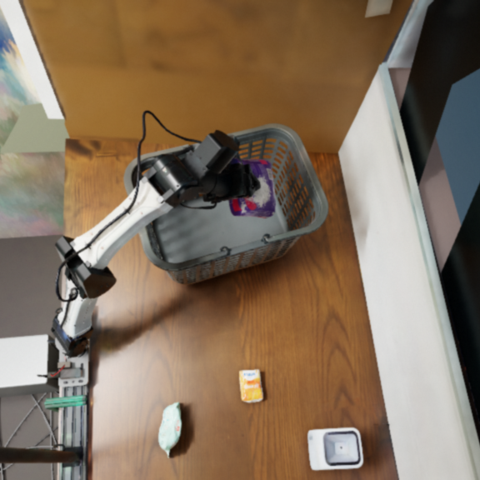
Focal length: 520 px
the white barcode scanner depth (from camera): 1.2 m
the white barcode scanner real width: 0.1 m
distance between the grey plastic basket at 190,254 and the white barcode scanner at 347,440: 0.6 m
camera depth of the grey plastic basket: 1.4 m
